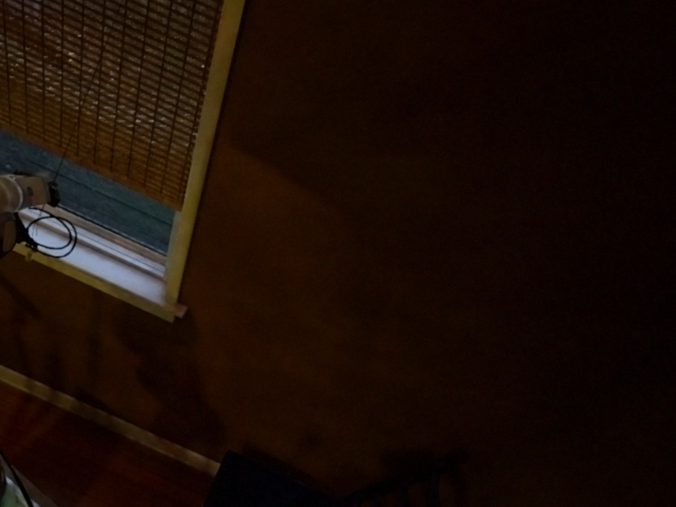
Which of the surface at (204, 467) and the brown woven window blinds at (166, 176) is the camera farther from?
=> Probably the surface at (204, 467).
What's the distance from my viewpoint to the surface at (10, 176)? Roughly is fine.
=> I'd say 98 cm.
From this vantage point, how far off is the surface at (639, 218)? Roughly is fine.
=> I'd estimate 97 cm.
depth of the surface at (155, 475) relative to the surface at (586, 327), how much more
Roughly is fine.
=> 81 cm farther.
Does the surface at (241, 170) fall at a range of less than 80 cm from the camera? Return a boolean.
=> false
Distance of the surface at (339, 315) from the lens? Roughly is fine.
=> Close to 132 cm.
